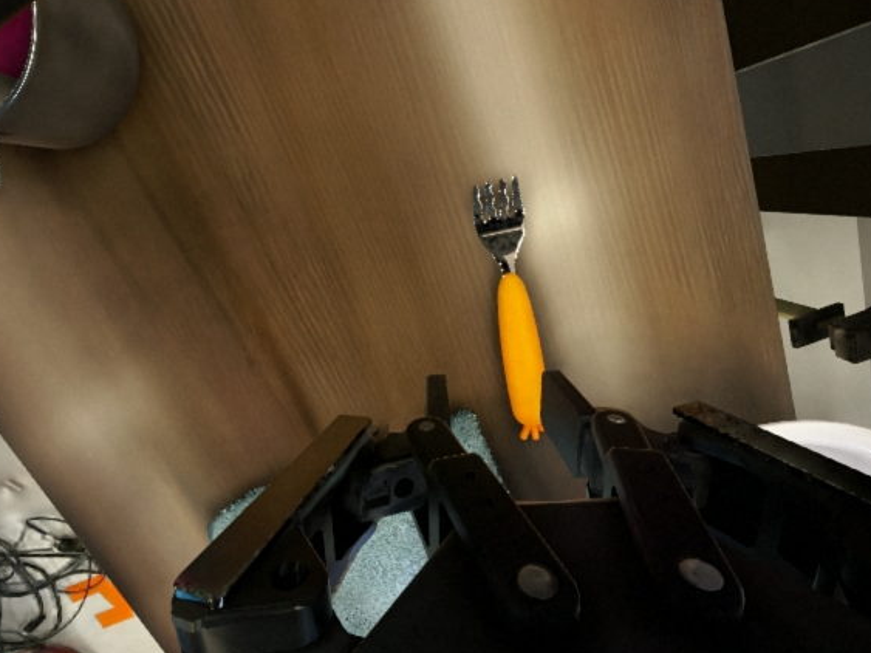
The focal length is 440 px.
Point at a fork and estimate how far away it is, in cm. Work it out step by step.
Location: (500, 237)
Opposite edges: (499, 220), (527, 437)
Span in the image = √((527 − 499)² + (437 − 220)²) = 219 px
Physical span ≈ 12.6 cm
Depth = focal length × physical span ÷ span in the image = 440 × 12.6 ÷ 219 = 25.3 cm
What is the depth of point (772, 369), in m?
0.271
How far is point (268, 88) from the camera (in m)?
0.217
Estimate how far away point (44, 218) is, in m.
0.227
